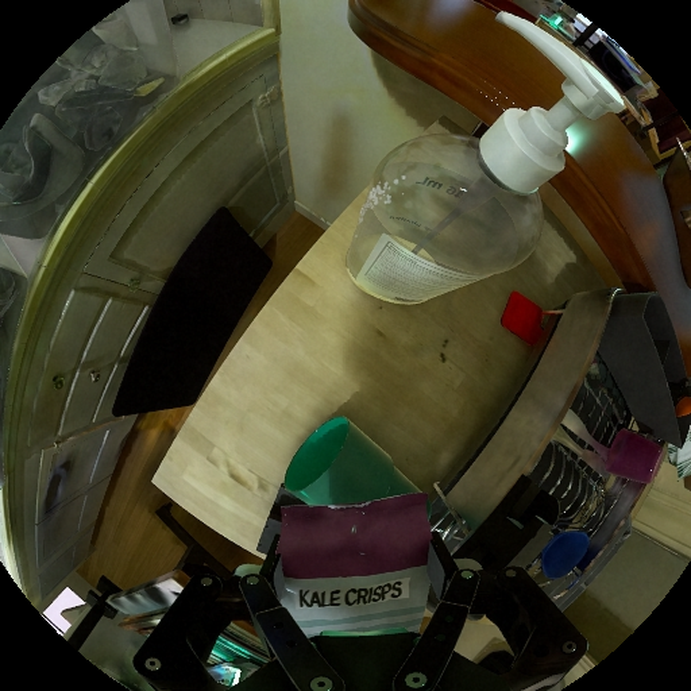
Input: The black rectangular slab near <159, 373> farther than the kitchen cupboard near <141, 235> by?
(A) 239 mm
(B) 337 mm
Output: B
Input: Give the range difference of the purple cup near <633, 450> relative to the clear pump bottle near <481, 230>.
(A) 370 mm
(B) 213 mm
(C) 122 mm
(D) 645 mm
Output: C
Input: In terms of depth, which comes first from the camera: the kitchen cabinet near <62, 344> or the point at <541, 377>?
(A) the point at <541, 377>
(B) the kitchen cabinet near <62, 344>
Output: A
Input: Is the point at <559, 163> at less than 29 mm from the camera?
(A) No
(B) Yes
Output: A
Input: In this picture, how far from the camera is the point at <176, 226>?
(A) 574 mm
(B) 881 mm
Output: A
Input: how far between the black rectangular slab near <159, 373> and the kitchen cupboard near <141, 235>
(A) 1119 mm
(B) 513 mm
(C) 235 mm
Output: B
